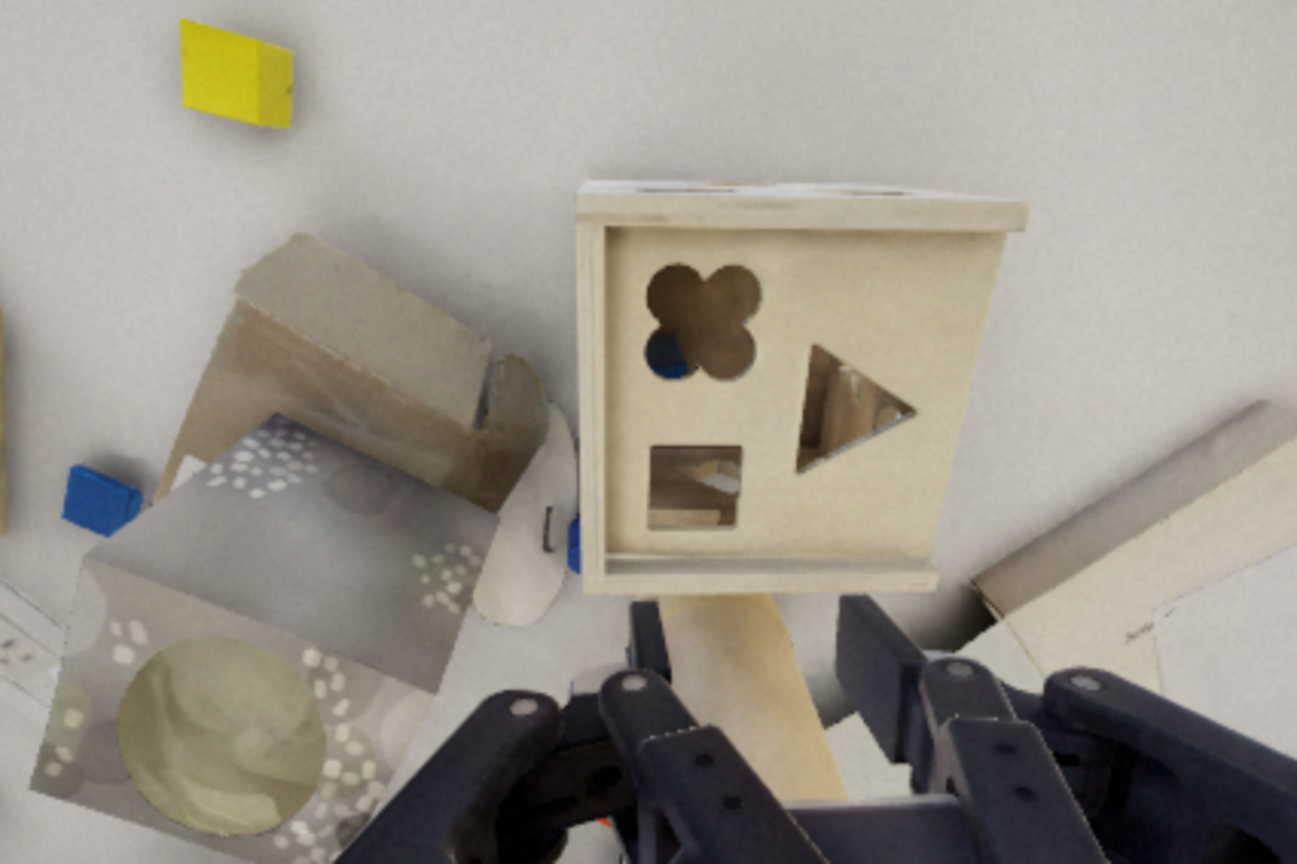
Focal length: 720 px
<question>How far is the brown cardboard box at (407, 380) from where the picture was taken (millimeters)? Leave out the unit.</question>
<answer>320</answer>
<question>How far from the wooden toy box at (801, 392) is the brown cardboard box at (407, 380) (millimeters)? Leave out the unit.</question>
<answer>175</answer>
<question>Judging by the image, how wide do you think the wooden toy box at (801, 392) is (millimeters)? Leave out the unit.</question>
<answer>138</answer>
